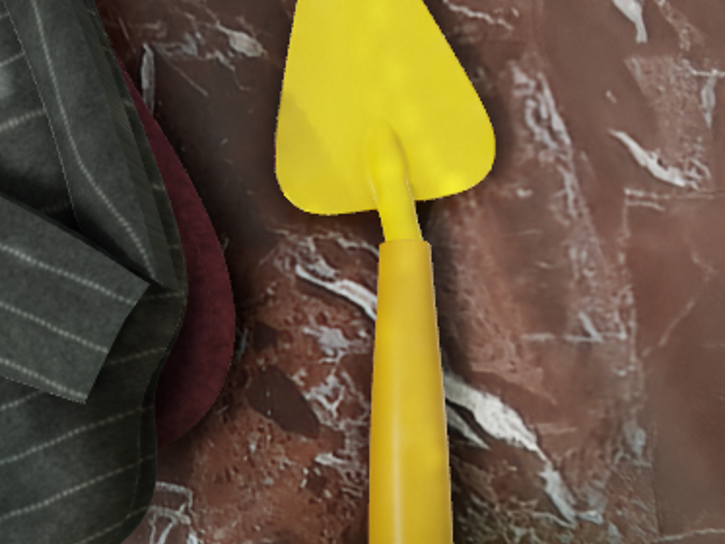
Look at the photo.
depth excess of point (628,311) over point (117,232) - 6.2 centimeters
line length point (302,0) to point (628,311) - 15.2 centimeters
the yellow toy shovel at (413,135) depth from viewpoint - 20.8 centimeters
